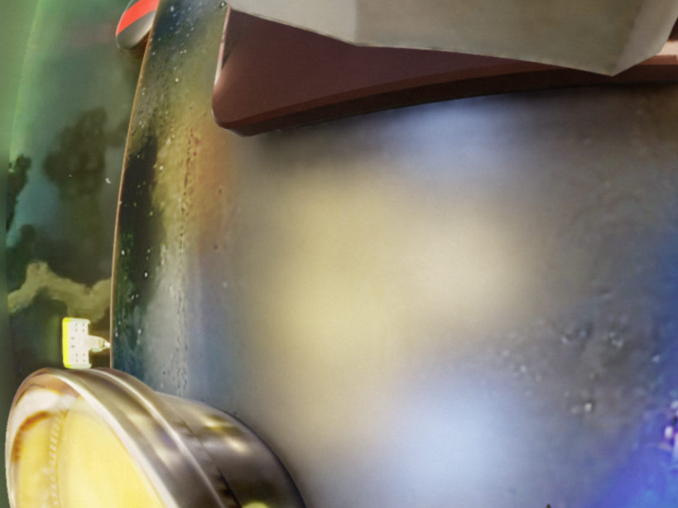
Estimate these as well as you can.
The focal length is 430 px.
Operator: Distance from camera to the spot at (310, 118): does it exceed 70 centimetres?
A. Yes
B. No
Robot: B
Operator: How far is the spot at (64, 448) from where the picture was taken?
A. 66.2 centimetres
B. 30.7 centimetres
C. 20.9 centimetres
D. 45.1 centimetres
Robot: B
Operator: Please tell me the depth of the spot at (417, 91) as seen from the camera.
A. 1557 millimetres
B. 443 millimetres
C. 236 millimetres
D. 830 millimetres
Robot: C
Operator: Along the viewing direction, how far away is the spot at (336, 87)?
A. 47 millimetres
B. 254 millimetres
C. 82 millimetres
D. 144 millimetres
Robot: B
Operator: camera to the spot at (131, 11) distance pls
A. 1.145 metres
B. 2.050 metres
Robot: A
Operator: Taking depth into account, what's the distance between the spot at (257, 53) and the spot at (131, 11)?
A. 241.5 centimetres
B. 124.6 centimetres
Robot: B
